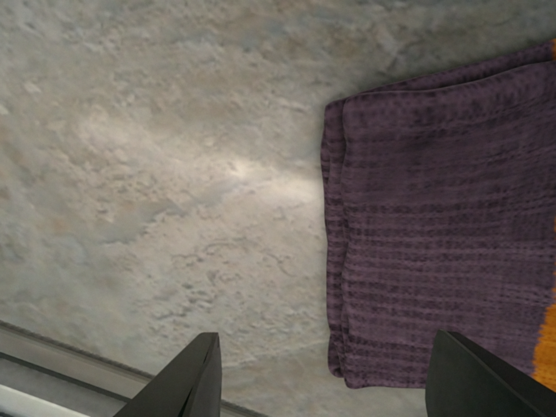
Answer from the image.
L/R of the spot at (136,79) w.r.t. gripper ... Left.
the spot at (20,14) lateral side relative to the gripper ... Left.
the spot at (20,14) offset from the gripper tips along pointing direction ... 6.0 centimetres.
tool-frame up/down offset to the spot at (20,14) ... Up 4.8 centimetres.
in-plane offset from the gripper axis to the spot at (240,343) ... Left 1.8 centimetres, down 4.0 centimetres.
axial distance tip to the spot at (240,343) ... 5.3 centimetres.
